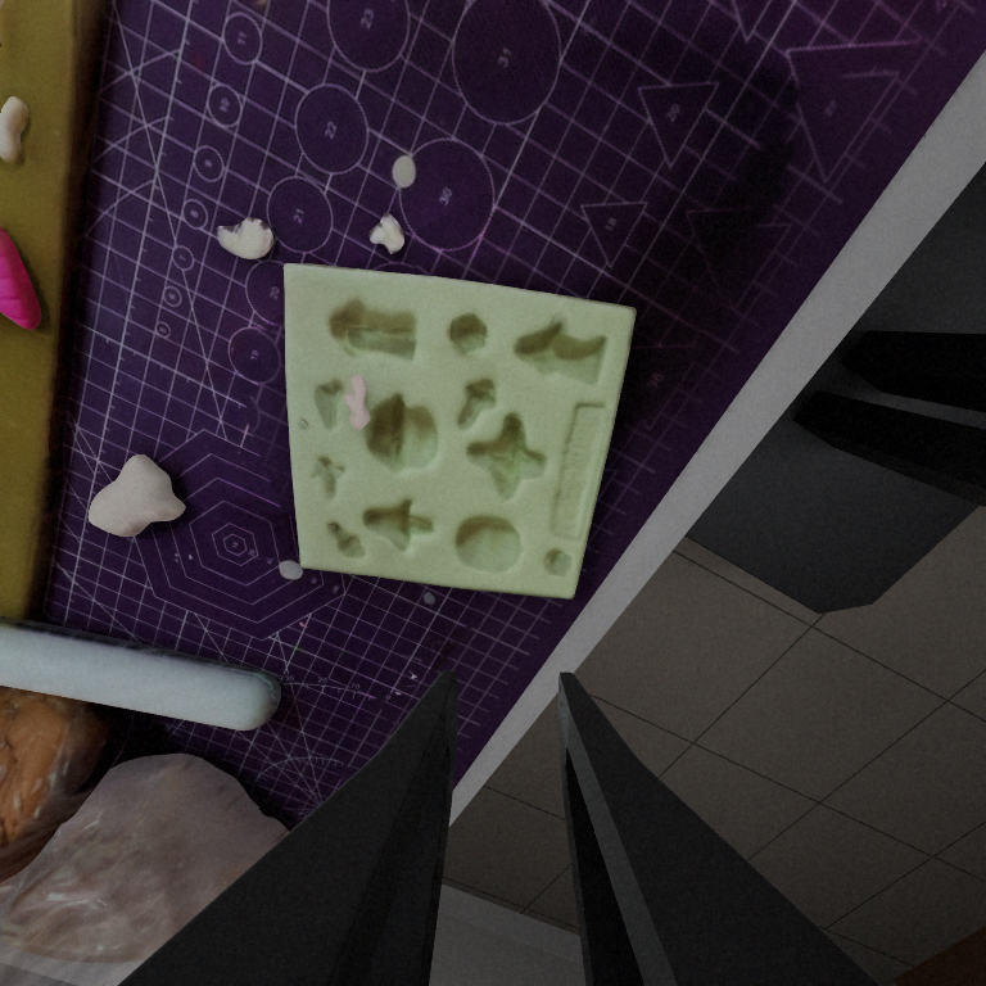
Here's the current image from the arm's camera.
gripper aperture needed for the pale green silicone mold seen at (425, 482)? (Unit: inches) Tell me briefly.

Looks like 4.4 in.

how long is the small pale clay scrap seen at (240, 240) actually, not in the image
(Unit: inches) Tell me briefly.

It comes to about 0.7 in.

